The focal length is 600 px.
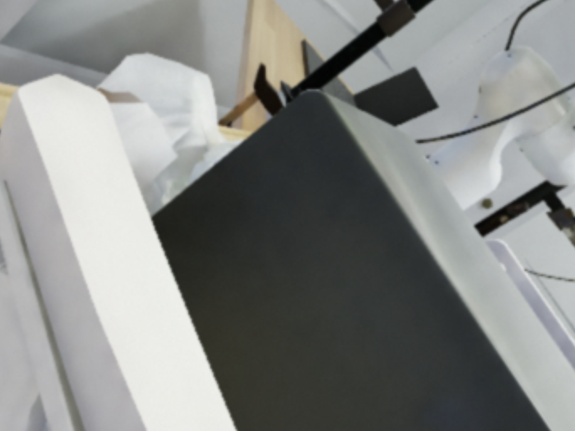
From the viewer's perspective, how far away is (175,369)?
0.453ft

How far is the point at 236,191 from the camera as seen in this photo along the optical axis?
315mm

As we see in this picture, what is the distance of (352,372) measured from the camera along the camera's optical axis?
0.291 metres

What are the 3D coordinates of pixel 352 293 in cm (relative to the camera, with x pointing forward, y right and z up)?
(29.1, 3.2, -3.8)

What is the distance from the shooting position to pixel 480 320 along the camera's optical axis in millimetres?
271

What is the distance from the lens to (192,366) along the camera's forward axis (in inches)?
5.65

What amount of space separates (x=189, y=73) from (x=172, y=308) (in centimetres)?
50.5

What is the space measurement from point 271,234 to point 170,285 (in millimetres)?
153

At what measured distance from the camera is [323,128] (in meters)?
0.295

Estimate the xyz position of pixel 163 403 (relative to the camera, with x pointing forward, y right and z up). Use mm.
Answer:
(128, -26, -40)

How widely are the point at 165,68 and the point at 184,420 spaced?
1.737 feet

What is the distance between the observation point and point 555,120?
0.922m

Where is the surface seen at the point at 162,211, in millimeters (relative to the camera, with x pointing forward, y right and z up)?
(333, -68, 2)

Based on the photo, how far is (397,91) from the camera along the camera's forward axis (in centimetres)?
181.3

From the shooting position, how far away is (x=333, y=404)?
0.296m
